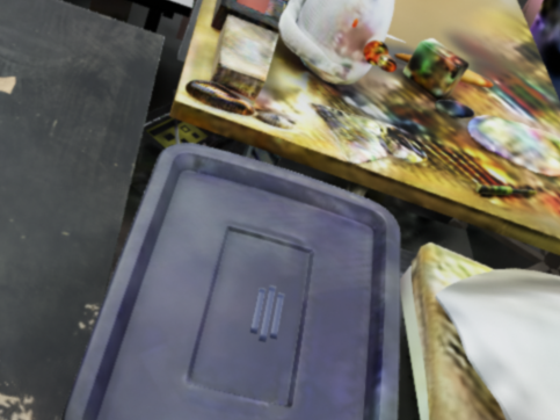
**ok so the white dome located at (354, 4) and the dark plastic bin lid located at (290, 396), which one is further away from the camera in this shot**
white dome

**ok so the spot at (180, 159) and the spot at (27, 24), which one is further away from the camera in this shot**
spot at (27, 24)

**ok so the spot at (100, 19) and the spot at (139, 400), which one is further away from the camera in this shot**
spot at (100, 19)

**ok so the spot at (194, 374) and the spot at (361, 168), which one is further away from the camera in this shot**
spot at (361, 168)

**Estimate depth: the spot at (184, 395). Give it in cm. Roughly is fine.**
59

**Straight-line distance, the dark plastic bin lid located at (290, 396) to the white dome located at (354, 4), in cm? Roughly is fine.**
71

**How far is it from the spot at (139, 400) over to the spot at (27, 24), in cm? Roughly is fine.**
69

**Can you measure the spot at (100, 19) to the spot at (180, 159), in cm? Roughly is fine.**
51

